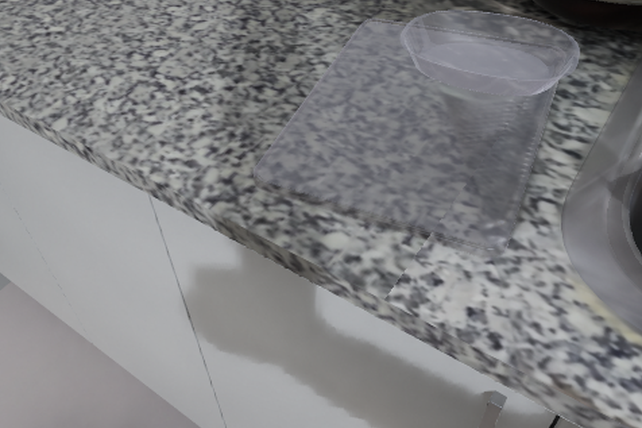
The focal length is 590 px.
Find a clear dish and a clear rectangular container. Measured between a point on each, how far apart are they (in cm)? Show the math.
Clear dish: pixel (453, 58), depth ≈ 58.7 cm
Clear rectangular container: pixel (382, 157), depth ≈ 50.1 cm
Difference in the image plane ≈ 13.8 cm
Depth difference = 58.7 - 50.1 = 8.6 cm
Distance = sqrt(difference in the image plane^2 + depth difference^2) = sqrt(13.8^2 + 8.6^2) = 16.3 cm
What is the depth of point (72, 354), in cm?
145.3
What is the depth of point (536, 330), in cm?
38.2
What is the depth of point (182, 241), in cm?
64.9
